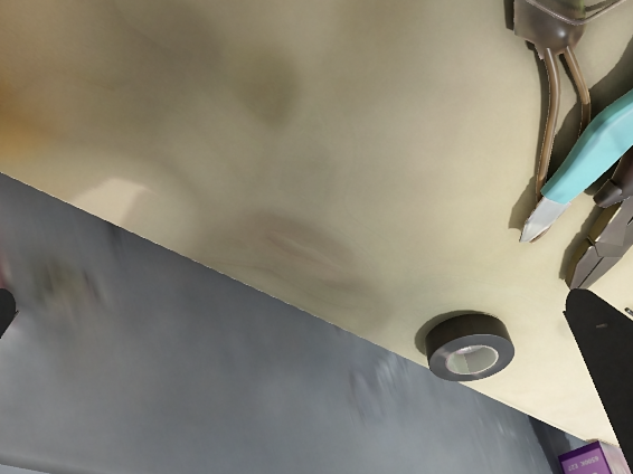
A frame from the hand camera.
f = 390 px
Would the black tape roll near (449, 352) make it through a 0.03m-wide passage? -> No.
